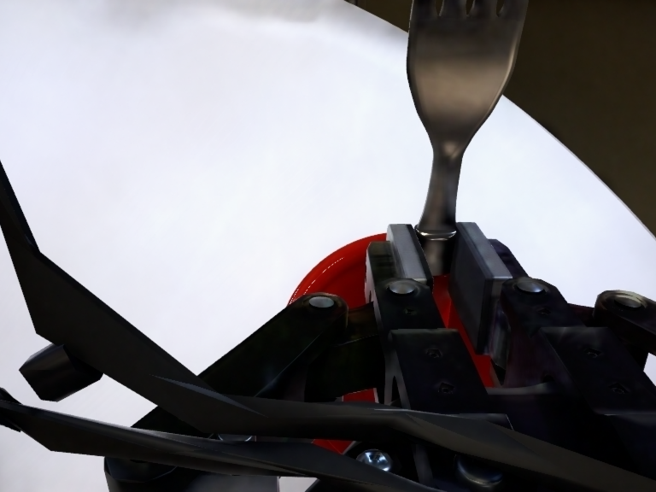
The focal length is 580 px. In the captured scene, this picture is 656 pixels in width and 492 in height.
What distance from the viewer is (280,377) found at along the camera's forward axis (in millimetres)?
100

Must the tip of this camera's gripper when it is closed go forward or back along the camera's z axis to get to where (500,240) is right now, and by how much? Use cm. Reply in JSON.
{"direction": "forward", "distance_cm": 12.9}

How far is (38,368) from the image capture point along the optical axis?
2.59 inches

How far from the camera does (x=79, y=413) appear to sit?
0.258 m

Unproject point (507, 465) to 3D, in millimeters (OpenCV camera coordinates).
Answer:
(21, 25, 66)

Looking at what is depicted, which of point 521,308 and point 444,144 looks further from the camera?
point 444,144

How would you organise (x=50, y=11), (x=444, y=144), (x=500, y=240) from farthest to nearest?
(x=50, y=11)
(x=500, y=240)
(x=444, y=144)

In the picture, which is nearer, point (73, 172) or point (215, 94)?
point (73, 172)

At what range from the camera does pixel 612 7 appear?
1.393 m

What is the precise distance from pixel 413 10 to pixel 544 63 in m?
1.326

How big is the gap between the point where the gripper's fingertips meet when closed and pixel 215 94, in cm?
21.1

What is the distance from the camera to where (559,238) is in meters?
0.301

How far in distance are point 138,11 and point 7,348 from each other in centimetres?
22.0

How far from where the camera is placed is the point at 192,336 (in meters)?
0.275

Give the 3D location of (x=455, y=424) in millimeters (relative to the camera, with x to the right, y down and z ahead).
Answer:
(15, 22, 70)

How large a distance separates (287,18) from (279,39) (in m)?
0.018

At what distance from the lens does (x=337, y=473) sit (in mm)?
67

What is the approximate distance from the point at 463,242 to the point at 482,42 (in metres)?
0.050

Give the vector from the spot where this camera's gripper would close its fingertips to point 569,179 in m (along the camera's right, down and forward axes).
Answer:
(0.102, -0.039, 0.146)

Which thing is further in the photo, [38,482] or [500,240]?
[500,240]

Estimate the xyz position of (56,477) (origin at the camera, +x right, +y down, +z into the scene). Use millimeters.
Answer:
(-117, 100, 247)

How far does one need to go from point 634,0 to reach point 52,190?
1.520 metres

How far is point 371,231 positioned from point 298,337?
0.641 ft

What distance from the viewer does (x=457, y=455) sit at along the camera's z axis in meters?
0.071

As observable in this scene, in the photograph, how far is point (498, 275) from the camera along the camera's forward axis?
0.439ft

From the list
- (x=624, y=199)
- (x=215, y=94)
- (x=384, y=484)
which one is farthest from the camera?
(x=624, y=199)

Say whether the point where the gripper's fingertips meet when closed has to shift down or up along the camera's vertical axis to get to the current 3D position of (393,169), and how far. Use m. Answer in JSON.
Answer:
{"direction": "up", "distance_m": 0.044}
